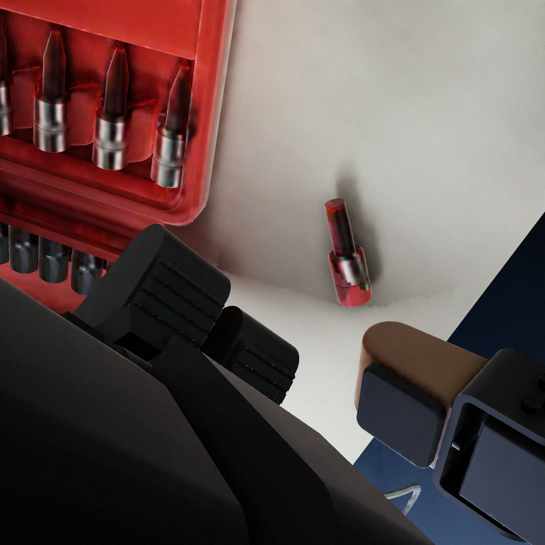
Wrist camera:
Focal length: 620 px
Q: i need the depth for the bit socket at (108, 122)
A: Close to 19.0 cm.
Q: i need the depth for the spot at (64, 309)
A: Close to 25.1 cm.
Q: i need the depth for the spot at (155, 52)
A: Close to 18.7 cm.
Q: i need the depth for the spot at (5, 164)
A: Close to 21.4 cm.
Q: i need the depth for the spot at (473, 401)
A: Close to 12.9 cm.
